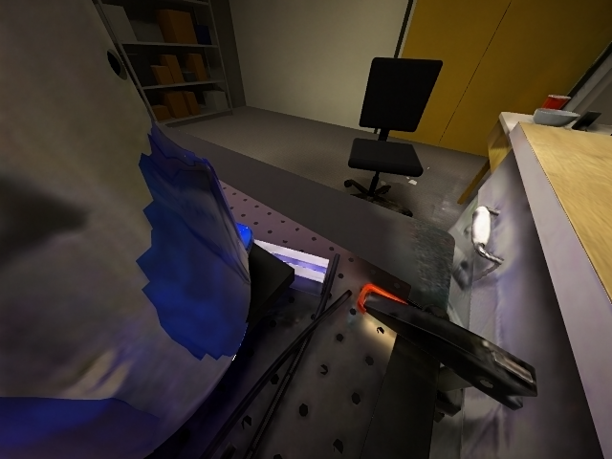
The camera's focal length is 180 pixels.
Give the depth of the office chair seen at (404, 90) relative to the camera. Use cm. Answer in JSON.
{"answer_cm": 128}

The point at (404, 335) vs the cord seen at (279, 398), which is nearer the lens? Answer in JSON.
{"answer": "cord seen at (279, 398)"}

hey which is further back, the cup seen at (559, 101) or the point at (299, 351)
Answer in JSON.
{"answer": "cup seen at (559, 101)"}

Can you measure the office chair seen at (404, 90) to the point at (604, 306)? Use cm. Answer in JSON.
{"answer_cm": 164}

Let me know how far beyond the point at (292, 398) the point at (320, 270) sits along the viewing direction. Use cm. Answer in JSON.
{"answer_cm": 5}

